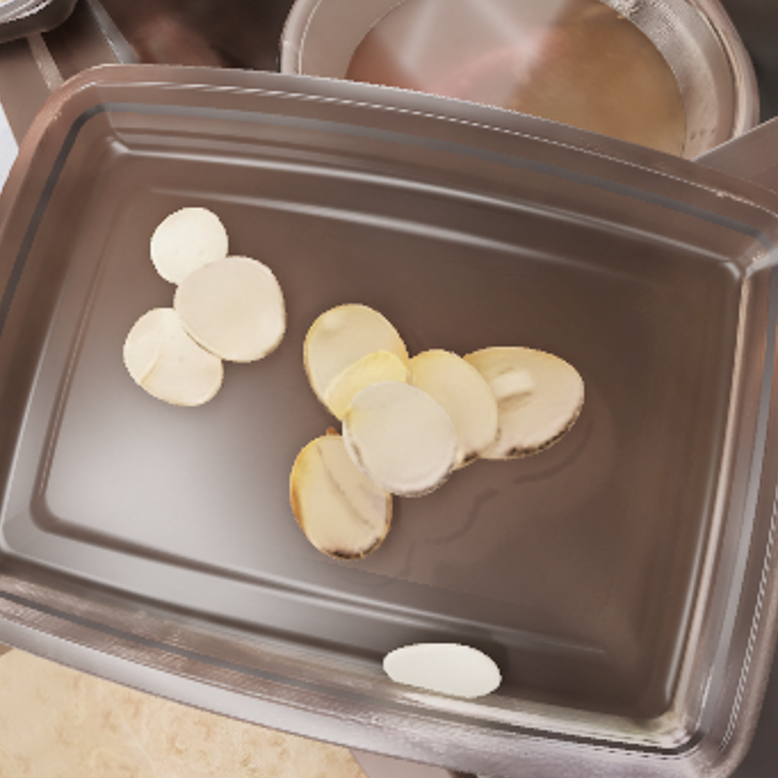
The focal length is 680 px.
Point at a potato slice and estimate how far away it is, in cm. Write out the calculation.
Position in the image: (315, 493)
Edges: (298, 456), (376, 548)
Size in the image = sqrt((376 - 298)^2 + (548 - 456)^2) = 121 px
Physical size ≈ 4.6 cm
Depth = focal length * physical size / size in the image = 680 * 4.6 / 121 = 25.9 cm
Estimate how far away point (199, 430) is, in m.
0.261
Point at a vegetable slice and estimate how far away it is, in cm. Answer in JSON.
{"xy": [179, 377], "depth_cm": 25.9}
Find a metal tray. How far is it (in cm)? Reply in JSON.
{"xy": [402, 195], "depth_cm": 27.3}
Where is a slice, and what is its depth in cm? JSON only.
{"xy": [357, 343], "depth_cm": 25.8}
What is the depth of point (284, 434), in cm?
26.2
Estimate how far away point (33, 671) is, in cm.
112.1
